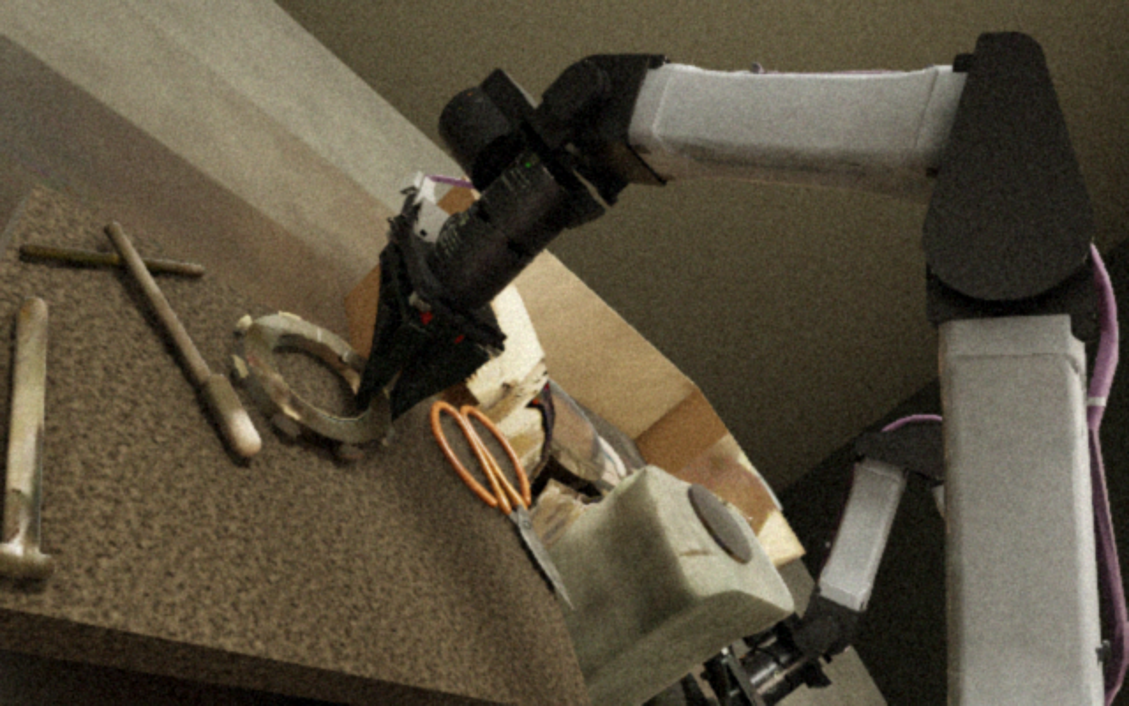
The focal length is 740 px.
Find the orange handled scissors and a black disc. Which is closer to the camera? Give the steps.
Orange handled scissors: at (523, 519), depth ≈ 59.0 cm
Black disc: at (711, 505), depth ≈ 72.7 cm
Depths: 59.0 < 72.7
Closer to the camera: orange handled scissors
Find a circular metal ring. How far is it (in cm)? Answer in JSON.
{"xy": [360, 438], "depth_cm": 48.1}
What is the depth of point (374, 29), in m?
1.923
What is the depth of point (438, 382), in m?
0.520
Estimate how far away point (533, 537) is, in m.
0.586
